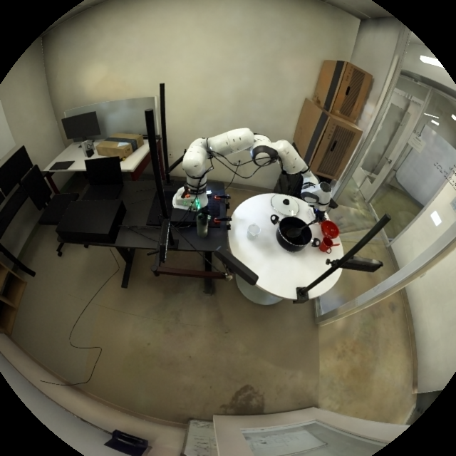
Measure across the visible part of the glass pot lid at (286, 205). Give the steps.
Physical size ~ 24.5 cm
Opposite edges: (271, 198), (298, 211)
Apparent size = sqrt((298 - 271)**2 + (211 - 198)**2) = 30 px
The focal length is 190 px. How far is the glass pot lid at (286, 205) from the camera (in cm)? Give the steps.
Depth = focal length * physical size / apparent size = 190 * 24.5 / 30 = 155.2 cm
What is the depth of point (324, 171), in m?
1.428
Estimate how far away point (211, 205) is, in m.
1.201
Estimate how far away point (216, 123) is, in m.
1.897
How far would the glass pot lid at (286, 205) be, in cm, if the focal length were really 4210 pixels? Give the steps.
Depth = focal length * physical size / apparent size = 4210 * 24.5 / 30 = 3438.2 cm
